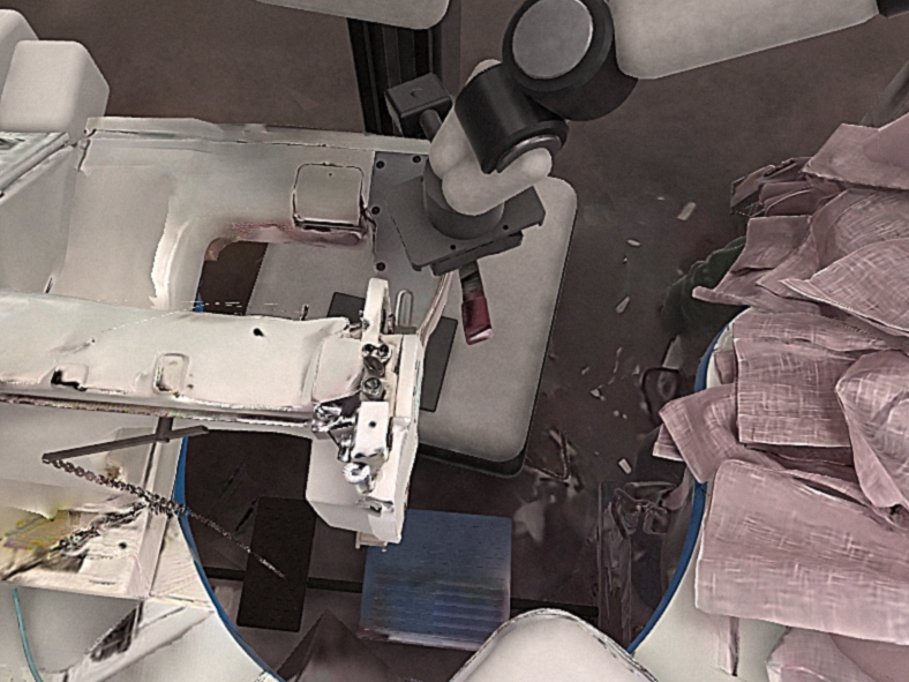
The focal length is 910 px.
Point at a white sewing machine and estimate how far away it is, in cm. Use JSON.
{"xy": [55, 234], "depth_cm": 83.3}
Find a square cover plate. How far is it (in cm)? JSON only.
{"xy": [317, 189], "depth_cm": 86.4}
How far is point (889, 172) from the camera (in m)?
0.783
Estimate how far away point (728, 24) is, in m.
0.451
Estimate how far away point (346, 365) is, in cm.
55.8
